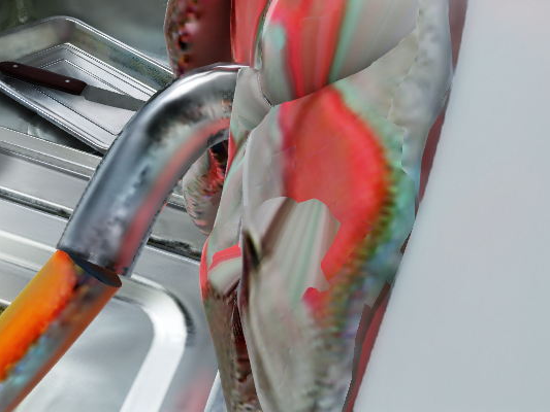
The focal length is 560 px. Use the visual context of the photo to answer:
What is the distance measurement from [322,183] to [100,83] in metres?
0.739

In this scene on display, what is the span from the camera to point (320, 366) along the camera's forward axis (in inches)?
4.15

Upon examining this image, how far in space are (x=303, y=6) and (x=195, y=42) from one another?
0.047m

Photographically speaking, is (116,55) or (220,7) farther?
(116,55)

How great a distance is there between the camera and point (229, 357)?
133mm

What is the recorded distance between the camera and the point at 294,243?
111 millimetres

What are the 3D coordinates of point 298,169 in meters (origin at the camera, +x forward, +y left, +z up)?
(0.113, -0.005, 0.007)

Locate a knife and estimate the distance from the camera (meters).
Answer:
(70,86), 0.741 meters

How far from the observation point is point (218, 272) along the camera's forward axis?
130mm

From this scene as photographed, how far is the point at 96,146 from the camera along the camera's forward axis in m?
0.631

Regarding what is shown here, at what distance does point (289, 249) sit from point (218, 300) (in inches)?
1.14

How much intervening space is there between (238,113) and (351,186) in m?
0.039

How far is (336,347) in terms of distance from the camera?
4.12 inches

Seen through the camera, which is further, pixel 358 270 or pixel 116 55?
pixel 116 55

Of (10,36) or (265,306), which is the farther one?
(10,36)

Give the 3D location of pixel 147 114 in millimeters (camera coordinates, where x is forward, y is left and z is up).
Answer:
(145, 33, 24)

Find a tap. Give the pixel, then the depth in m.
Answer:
(167, 140), 0.143 m

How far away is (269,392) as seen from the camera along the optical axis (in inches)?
4.43

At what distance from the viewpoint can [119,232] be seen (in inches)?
5.51
